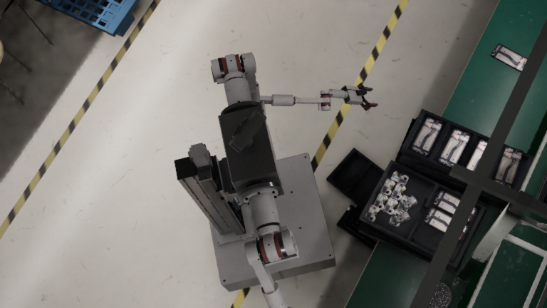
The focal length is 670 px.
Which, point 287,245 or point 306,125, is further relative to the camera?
point 306,125

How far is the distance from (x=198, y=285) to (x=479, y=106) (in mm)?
1734

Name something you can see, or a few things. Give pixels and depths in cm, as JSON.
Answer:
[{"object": "black tray", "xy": [425, 186], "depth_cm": 279.8}]

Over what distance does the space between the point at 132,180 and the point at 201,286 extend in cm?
75.1

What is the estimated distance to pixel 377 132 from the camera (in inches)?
150.02

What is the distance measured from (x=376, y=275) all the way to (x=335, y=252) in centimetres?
81.7

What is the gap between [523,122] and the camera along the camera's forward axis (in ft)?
9.661

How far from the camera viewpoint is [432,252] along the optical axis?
269.8 cm

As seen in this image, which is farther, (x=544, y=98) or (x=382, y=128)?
(x=382, y=128)

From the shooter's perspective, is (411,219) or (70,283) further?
(70,283)

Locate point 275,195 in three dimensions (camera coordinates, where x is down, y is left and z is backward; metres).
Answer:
(0.153, -0.007, -2.450)

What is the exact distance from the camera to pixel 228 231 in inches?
127.62

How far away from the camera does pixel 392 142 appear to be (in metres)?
3.776

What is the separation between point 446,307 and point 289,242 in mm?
803

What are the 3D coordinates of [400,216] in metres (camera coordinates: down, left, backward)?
(0.257, -0.525, -2.759)

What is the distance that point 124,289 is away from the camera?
143.86 inches

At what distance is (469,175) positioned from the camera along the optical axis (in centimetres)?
179.7

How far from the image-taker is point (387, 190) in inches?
110.60
